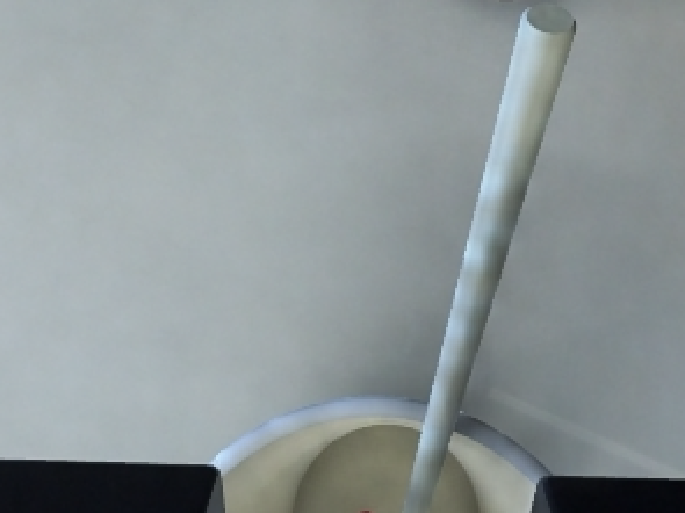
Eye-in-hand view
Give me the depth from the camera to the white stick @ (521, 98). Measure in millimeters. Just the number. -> 82
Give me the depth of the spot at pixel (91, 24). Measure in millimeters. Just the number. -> 285
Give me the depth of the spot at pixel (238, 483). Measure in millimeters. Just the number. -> 180
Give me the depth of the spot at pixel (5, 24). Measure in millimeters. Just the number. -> 287
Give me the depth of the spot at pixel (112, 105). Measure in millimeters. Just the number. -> 283
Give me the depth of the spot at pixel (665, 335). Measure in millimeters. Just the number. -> 267
